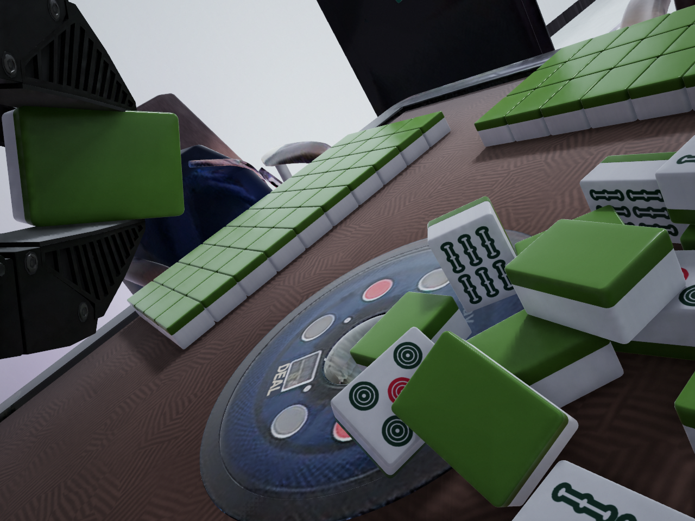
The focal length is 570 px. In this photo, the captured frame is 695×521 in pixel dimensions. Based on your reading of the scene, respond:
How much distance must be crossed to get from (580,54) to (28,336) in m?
0.52

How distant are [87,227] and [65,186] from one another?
0.01 meters

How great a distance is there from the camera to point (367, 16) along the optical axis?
4.445ft

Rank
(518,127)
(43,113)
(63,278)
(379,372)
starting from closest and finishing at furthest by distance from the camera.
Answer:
1. (63,278)
2. (43,113)
3. (379,372)
4. (518,127)

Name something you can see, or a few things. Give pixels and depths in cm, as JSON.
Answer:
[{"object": "green tile", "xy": [586, 285], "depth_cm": 19.1}]

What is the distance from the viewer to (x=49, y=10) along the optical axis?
14.2 cm

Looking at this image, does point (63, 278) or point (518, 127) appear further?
point (518, 127)

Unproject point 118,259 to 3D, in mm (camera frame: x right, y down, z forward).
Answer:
(-73, 0, 181)

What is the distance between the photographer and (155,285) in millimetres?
637

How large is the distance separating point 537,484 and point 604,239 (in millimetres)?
90

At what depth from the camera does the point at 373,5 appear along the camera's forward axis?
1.33 meters

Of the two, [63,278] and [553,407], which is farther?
[553,407]

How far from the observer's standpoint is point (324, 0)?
4.490 feet

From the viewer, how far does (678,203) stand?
0.23 m

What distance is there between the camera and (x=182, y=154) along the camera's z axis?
1.56m

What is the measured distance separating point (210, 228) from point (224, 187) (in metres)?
0.14

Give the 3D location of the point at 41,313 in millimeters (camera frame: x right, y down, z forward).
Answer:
(-74, 13, 136)

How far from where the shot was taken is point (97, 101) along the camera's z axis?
0.17 meters
